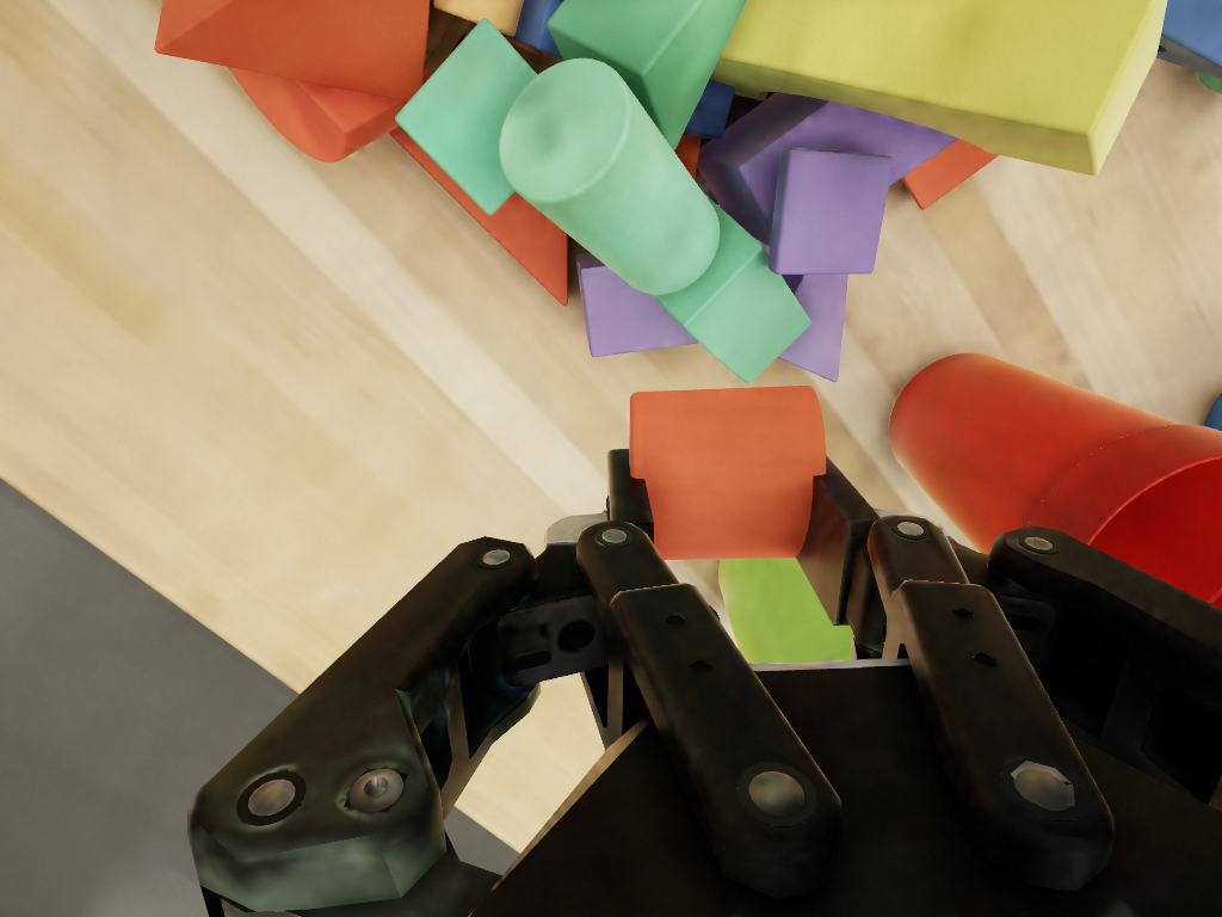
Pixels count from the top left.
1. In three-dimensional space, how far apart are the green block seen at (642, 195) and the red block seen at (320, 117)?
Somewhere around 11.0 cm.
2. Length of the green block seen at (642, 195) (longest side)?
It comes to about 7.7 cm.
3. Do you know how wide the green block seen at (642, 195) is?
Roughly 3.8 cm.
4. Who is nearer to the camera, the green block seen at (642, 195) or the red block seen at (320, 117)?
the green block
